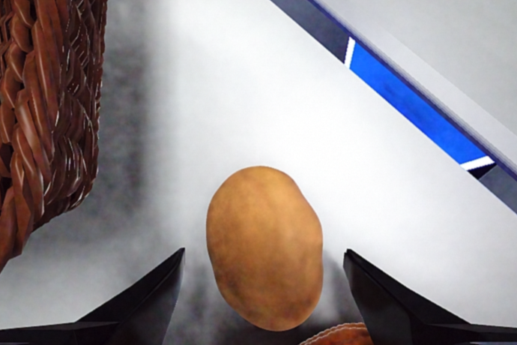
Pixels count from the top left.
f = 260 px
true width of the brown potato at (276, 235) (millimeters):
59
